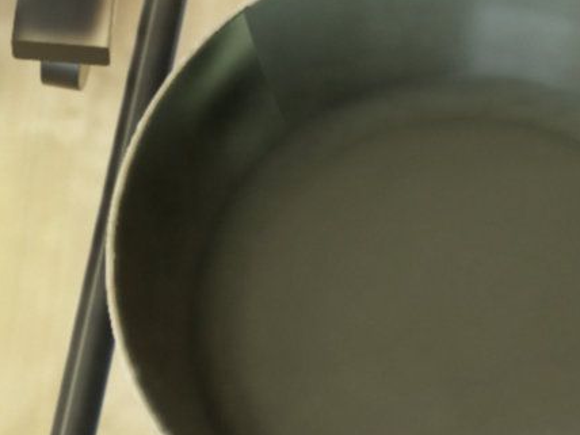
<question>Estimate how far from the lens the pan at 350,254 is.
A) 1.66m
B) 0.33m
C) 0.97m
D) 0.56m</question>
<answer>A</answer>
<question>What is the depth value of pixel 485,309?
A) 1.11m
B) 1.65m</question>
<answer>B</answer>
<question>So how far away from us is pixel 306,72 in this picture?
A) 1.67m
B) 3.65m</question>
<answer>A</answer>
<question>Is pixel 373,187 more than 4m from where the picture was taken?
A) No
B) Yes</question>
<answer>A</answer>
